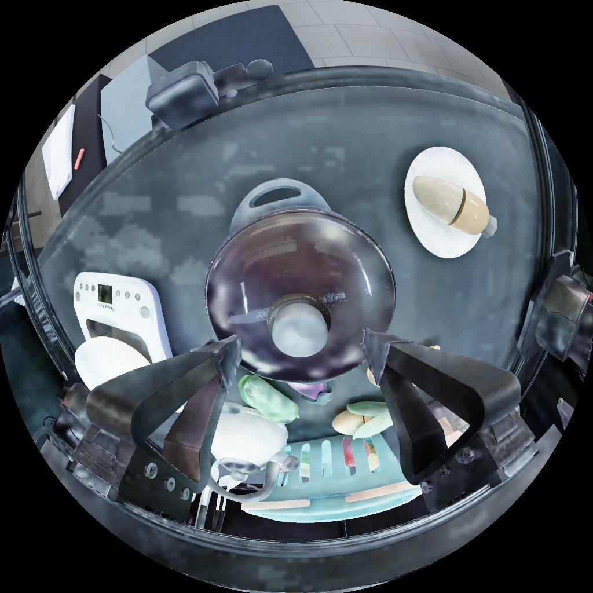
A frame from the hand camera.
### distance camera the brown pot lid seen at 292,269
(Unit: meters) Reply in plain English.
Estimated at 0.099 m.

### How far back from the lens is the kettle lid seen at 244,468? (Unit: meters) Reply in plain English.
I'd estimate 0.193 m.

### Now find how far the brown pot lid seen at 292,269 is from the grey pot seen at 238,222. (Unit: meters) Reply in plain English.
approx 0.044 m

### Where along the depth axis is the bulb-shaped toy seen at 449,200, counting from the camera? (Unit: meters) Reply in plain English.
The bulb-shaped toy seen at 449,200 sits about 0.111 m away.

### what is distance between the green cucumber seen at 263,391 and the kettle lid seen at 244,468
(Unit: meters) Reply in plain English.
I get 0.128 m.

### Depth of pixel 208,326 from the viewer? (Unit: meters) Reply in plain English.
Close to 0.194 m.

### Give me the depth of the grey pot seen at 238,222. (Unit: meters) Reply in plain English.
Depth: 0.109 m.

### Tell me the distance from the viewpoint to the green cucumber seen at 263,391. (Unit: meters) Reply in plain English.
It's about 0.192 m away.

